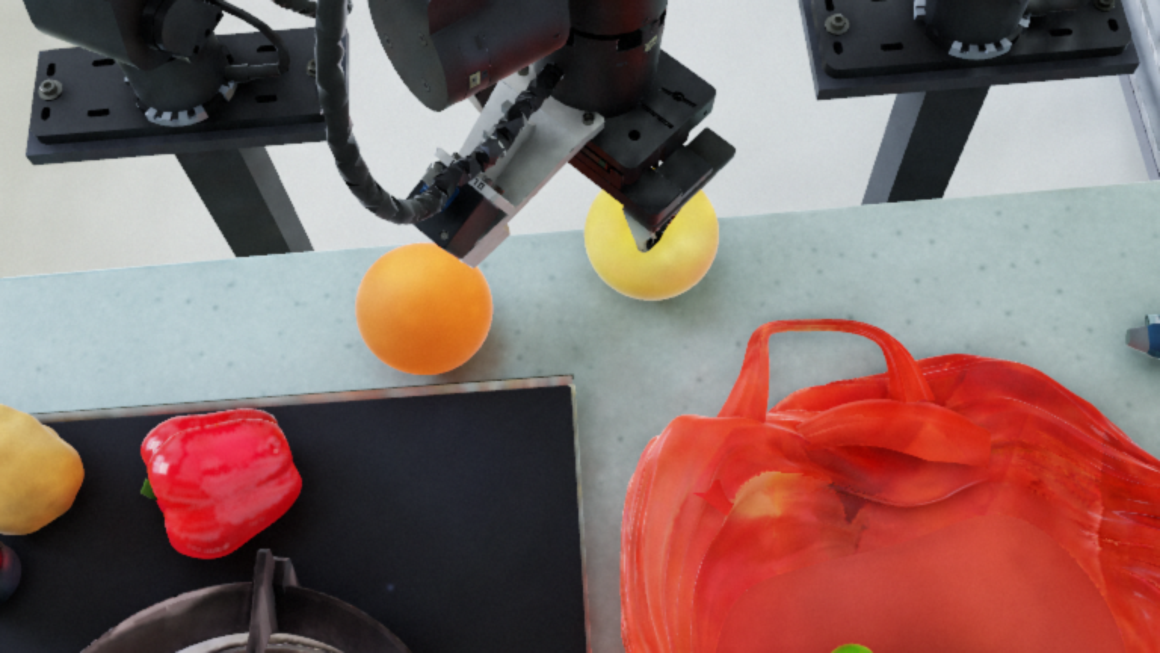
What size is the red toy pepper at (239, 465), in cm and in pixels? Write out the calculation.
True size ≈ 7.4 cm
Endpoints: (158, 506), (286, 442)
Apparent size = sqrt((286 - 158)^2 + (506 - 442)^2) = 143 px
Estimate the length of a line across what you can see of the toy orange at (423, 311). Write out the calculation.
True size ≈ 7.6 cm
Endpoints: (364, 278), (481, 343)
Apparent size = sqrt((481 - 364)^2 + (343 - 278)^2) = 134 px
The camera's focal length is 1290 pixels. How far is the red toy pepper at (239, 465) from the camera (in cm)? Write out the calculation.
Distance from the camera = focal length * true size / apparent size = 1290 * 7.4 / 143 = 66.8 cm
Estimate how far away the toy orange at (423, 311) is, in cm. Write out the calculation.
Distance from the camera = focal length * true size / apparent size = 1290 * 7.6 / 134 = 73.2 cm
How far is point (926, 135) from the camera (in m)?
0.934
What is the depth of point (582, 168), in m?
0.600
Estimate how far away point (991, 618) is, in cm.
69.9
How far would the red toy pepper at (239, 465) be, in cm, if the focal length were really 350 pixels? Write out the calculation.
Distance from the camera = focal length * true size / apparent size = 350 * 7.4 / 143 = 18.1 cm
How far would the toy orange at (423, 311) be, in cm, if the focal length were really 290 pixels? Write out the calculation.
Distance from the camera = focal length * true size / apparent size = 290 * 7.6 / 134 = 16.4 cm
